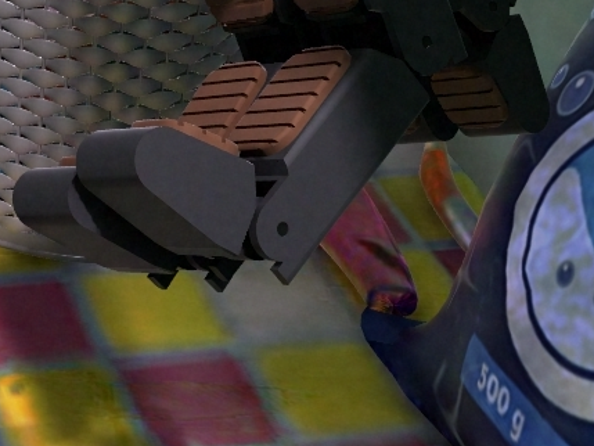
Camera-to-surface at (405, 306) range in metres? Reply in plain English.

Roughly 0.602 m.

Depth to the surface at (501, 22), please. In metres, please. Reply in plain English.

0.428 m, roughly.

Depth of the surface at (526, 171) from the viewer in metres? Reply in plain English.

About 0.526 m from the camera.

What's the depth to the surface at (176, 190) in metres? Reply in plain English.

Roughly 0.311 m.

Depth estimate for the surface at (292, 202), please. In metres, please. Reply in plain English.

Depth: 0.324 m.

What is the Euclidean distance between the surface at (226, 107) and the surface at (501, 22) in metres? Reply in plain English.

Roughly 0.100 m in a straight line.

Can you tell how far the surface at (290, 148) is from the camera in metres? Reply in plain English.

About 0.325 m from the camera.

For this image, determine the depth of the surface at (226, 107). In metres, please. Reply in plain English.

Roughly 0.351 m from the viewpoint.

